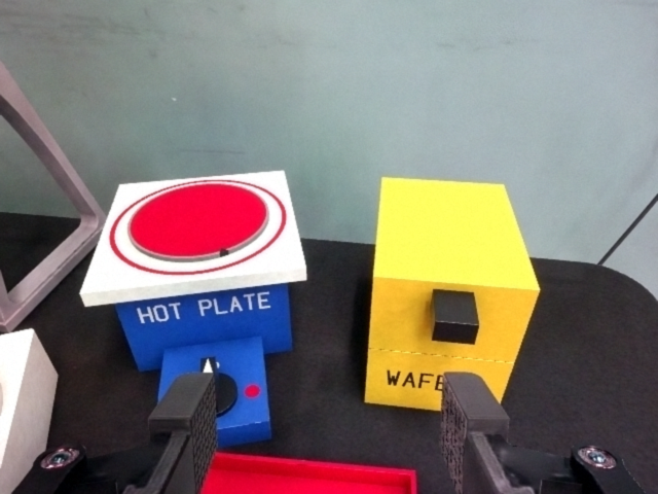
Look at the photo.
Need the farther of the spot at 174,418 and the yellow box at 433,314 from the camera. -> yellow box at 433,314
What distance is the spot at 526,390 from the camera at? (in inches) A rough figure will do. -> 14
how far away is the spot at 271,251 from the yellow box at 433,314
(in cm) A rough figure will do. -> 13
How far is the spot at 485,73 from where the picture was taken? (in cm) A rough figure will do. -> 67
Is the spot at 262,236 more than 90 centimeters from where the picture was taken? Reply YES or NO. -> NO.
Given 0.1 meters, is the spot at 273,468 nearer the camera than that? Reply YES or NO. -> NO.
